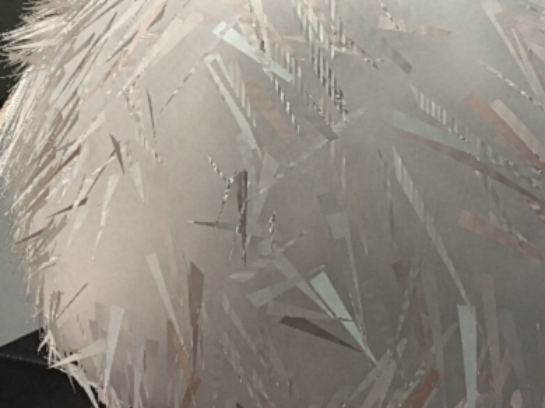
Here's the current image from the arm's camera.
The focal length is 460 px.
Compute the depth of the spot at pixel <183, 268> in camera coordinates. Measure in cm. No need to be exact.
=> It's 2cm away.
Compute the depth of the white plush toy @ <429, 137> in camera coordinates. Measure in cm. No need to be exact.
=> It's 2cm away.
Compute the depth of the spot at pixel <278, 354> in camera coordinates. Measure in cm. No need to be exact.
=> It's 2cm away.
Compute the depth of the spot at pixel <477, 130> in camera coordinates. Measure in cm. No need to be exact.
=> It's 2cm away.
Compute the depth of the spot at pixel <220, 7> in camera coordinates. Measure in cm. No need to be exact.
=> It's 2cm away.
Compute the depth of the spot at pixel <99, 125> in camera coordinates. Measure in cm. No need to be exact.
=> It's 3cm away.
